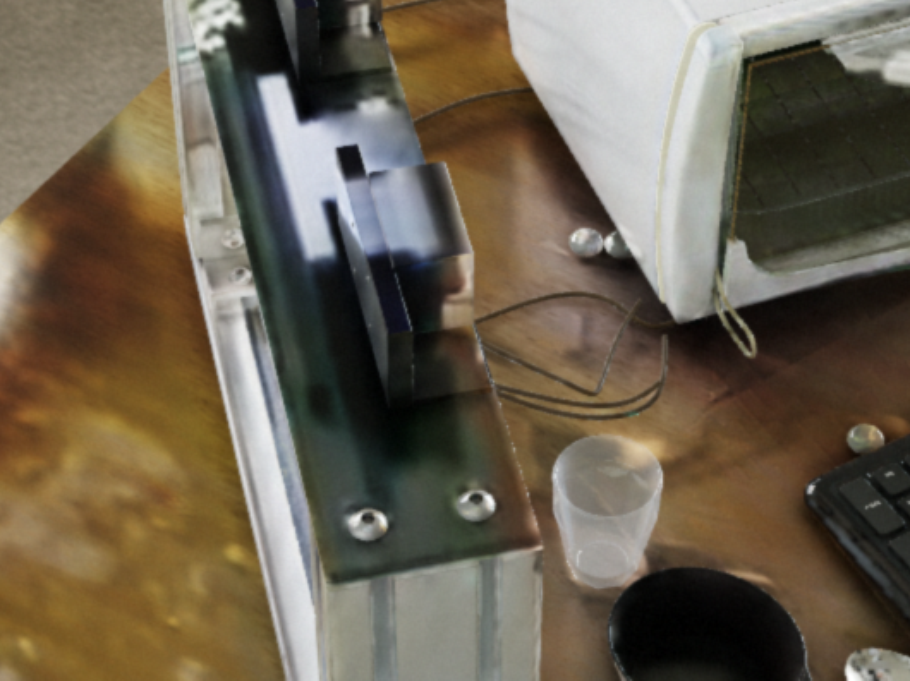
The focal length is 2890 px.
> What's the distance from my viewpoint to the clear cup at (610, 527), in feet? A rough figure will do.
4 feet
